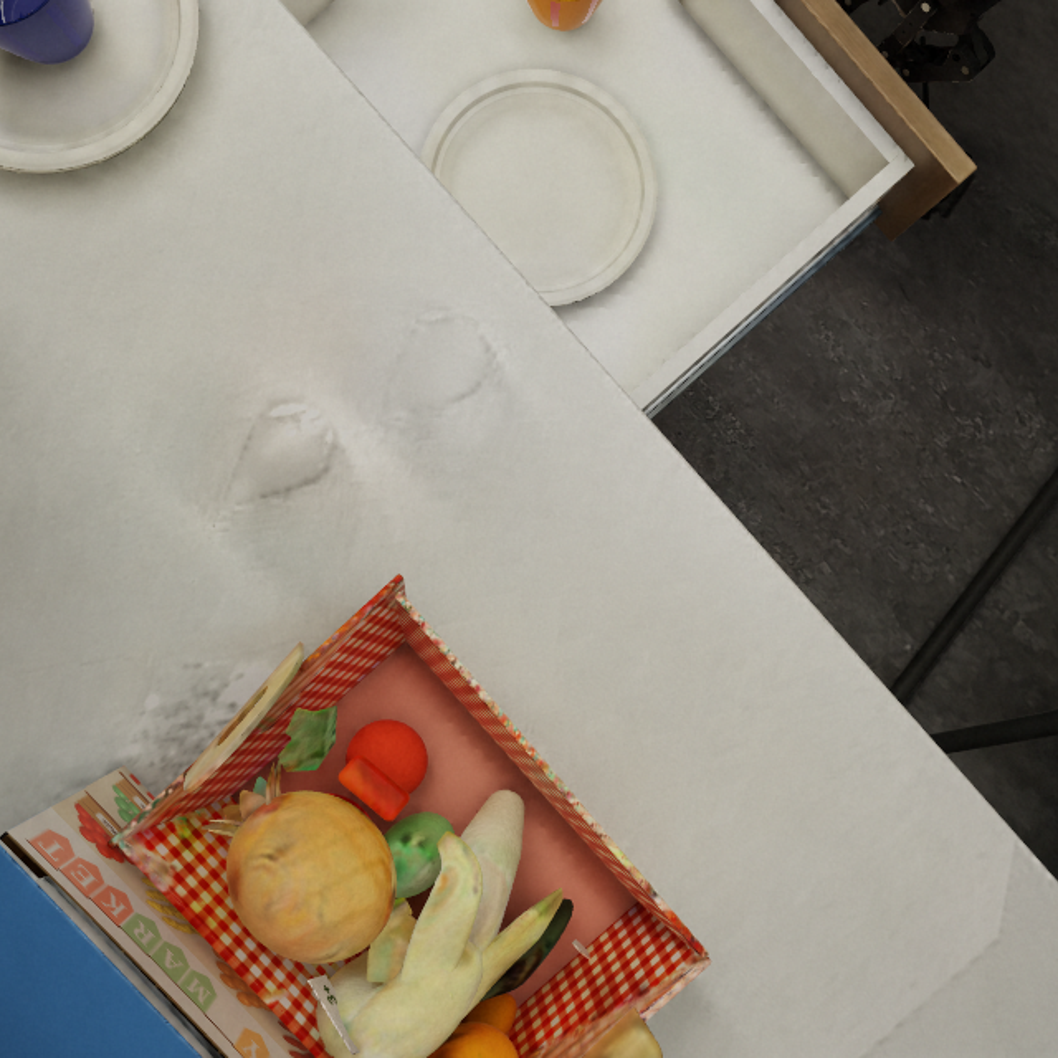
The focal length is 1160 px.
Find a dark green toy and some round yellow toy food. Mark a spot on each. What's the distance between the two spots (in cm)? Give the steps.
Dark green toy: pixel (528, 967), depth ≈ 63.0 cm
Round yellow toy food: pixel (318, 852), depth ≈ 57.9 cm
Difference across the image ≈ 12.5 cm
Depth difference = 63.0 - 57.9 = 5.1 cm
Straight-line distance = √(difference across the image² + depth difference²) = √(12.5² + 5.1²) = 13.5 cm
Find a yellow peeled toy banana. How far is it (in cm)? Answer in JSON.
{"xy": [392, 1000], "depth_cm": 59.4}
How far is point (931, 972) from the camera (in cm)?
73.6
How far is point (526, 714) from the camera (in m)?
0.712
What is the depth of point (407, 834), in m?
0.645
